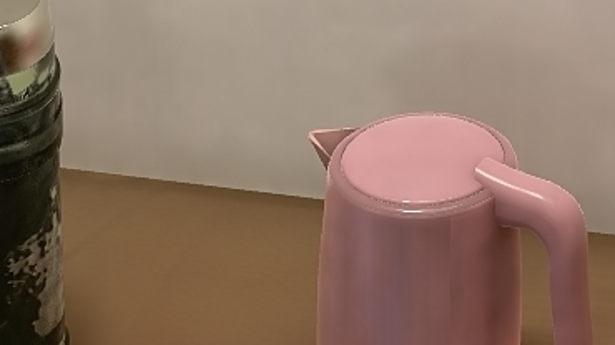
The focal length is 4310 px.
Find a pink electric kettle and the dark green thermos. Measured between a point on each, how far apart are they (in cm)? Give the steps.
Pink electric kettle: pixel (419, 228), depth ~ 284.8 cm
Dark green thermos: pixel (9, 249), depth ~ 293.5 cm
Difference across the image ~ 27.3 cm
Depth difference = 293.5 - 284.8 = 8.7 cm
Straight-line distance = sqrt(difference across the image**2 + depth difference**2) = sqrt(27.3**2 + 8.7**2) = 28.7 cm
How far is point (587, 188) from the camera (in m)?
3.176
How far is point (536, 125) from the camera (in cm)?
315.3
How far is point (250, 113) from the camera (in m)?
3.211
